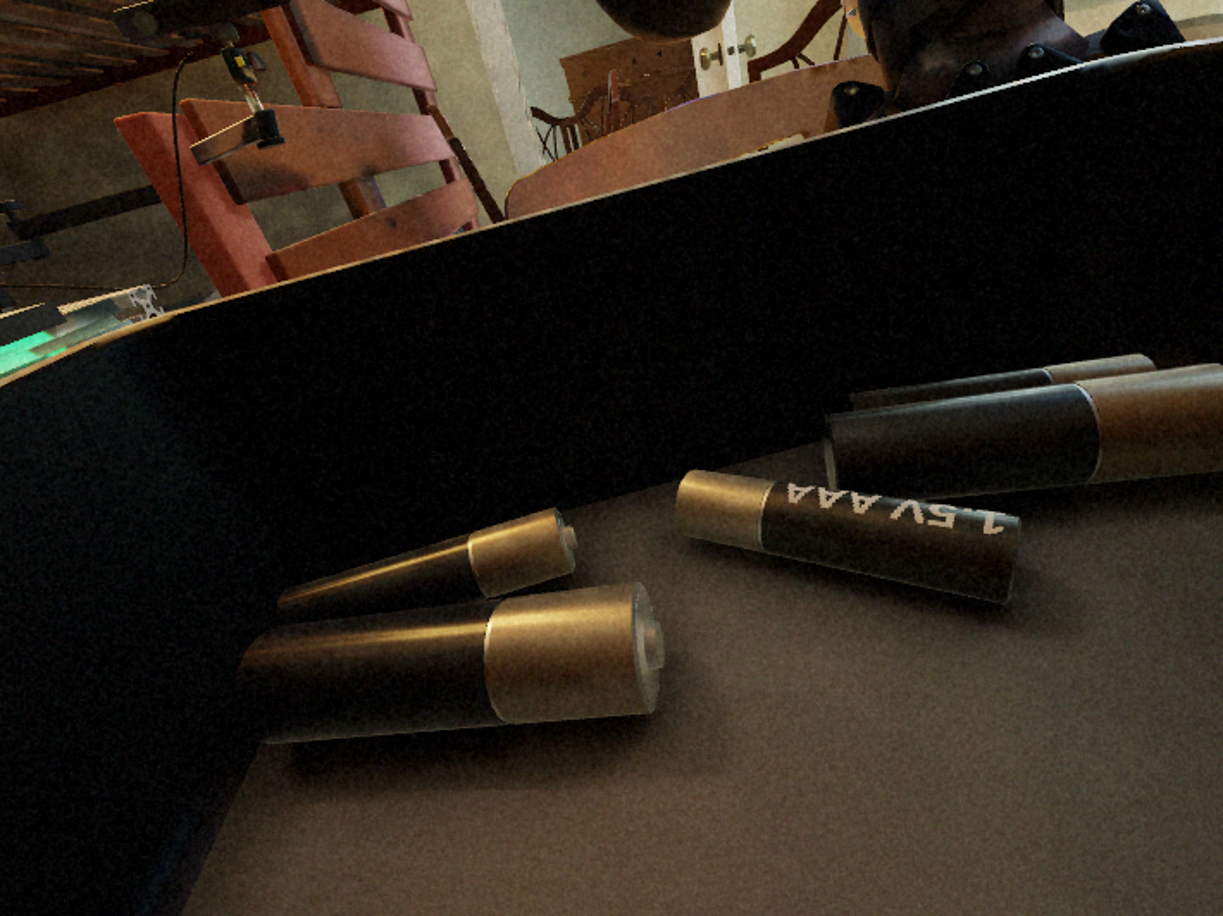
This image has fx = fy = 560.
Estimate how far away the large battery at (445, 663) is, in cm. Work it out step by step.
Physical size ≈ 5.0 cm
Edge pixels: (234, 680), (662, 646)
Apparent size = √((662 − 234)² + (680 − 646)²) = 429 px
Depth = focal length × physical size ÷ apparent size = 560 × 5.0 ÷ 429 = 6.5 cm
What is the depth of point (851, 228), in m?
0.091
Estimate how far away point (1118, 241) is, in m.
0.092
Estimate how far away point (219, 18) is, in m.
0.593
